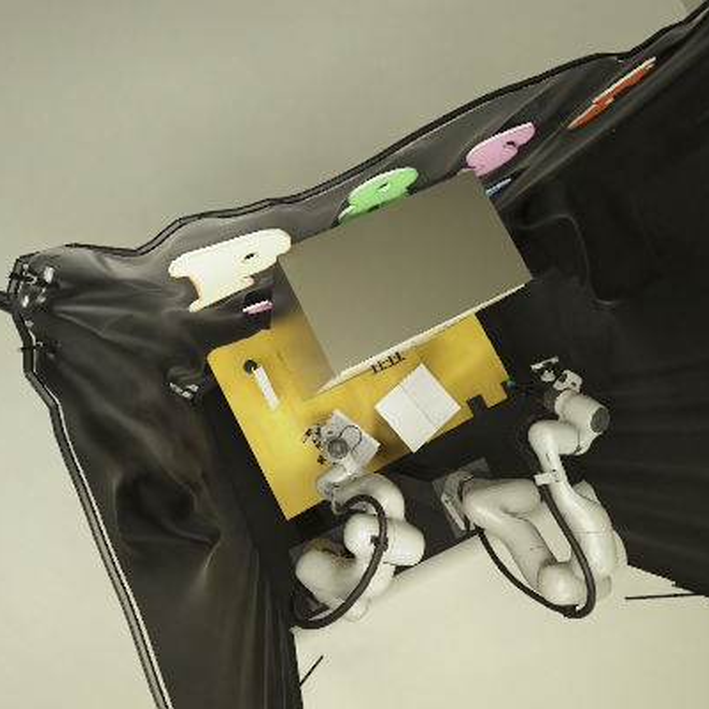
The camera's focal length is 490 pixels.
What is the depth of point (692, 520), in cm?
238.1
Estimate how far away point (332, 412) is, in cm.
216.7
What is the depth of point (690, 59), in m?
1.437
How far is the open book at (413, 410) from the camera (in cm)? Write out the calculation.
Actual size: about 29.9 cm
Edges: (393, 430), (441, 385)
Apparent size = sqrt((441 - 393)^2 + (430 - 385)^2) = 66 px
Distance from the camera = focal length * actual size / apparent size = 490 * 29.9 / 66 = 222.0 cm
